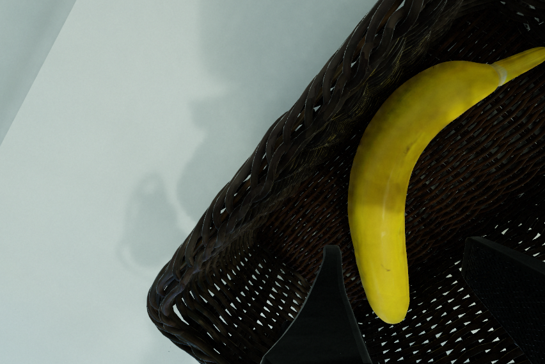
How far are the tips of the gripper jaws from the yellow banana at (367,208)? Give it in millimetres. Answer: 38 mm
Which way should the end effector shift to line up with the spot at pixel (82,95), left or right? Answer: Left
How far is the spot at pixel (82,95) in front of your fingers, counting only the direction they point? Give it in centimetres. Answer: 13.3 cm
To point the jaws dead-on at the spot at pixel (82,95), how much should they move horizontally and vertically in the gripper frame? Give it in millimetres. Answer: 245 mm left, 77 mm up
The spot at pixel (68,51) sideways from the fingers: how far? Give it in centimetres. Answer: 24.8 cm left
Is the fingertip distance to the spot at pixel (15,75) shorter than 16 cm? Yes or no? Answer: No
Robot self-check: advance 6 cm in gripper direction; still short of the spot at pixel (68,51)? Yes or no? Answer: Yes
